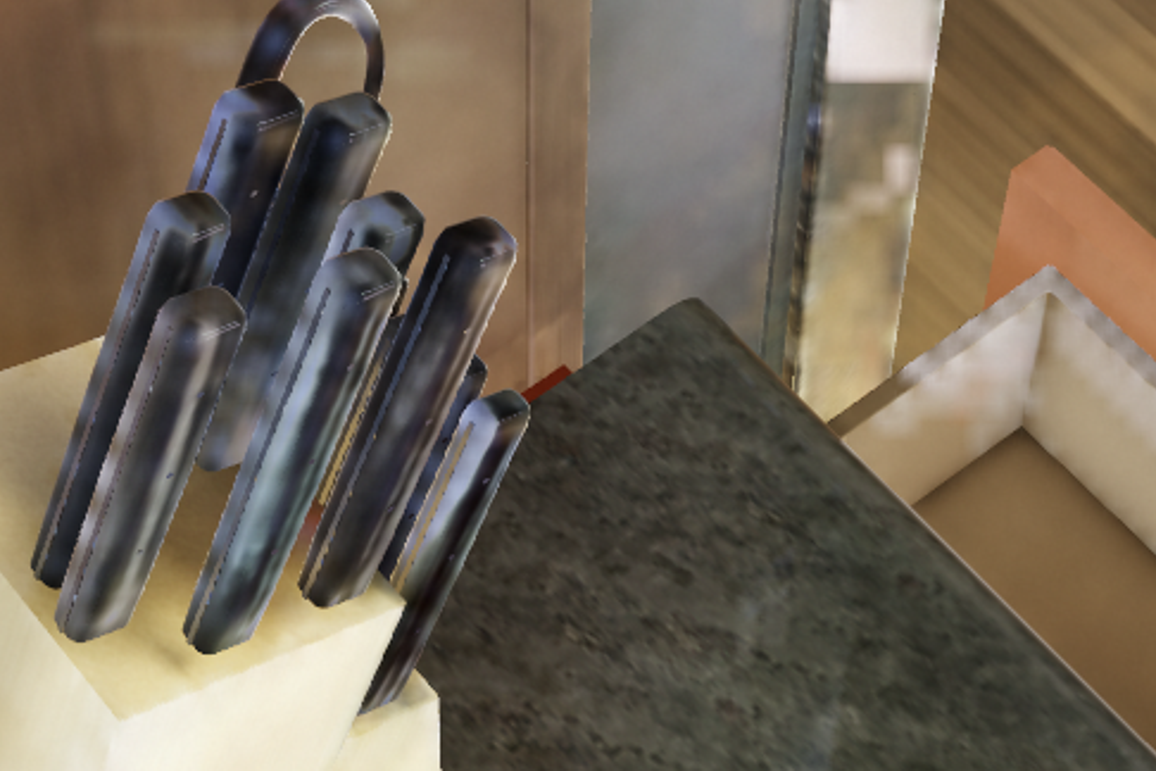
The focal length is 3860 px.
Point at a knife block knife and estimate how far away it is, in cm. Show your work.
Location: (248, 550)
Edge pixels: (252, 436), (325, 467)
Apparent span = √((325 − 252)² + (467 − 436)²) = 79 px
Actual span ≈ 1.9 cm
Depth = focal length × actual span / apparent span = 3860 × 1.9 / 79 = 92.8 cm
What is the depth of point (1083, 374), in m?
1.33
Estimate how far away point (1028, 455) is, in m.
1.39
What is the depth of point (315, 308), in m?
0.85
